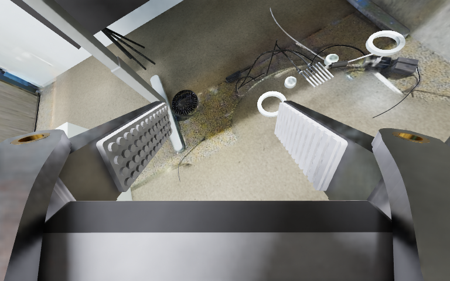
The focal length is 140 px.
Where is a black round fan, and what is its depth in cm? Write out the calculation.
Location: (180, 108)
Edge pixels: (171, 103), (199, 103)
Span in the image = 199 - 171 = 28 px
Real span ≈ 17.9 cm
Depth = focal length · real span / span in the image = 140 · 17.9 / 28 = 89.5 cm
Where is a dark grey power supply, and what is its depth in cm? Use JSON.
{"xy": [408, 67], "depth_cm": 68.8}
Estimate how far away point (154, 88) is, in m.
1.038
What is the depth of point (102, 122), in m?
1.105
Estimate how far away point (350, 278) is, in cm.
1.5
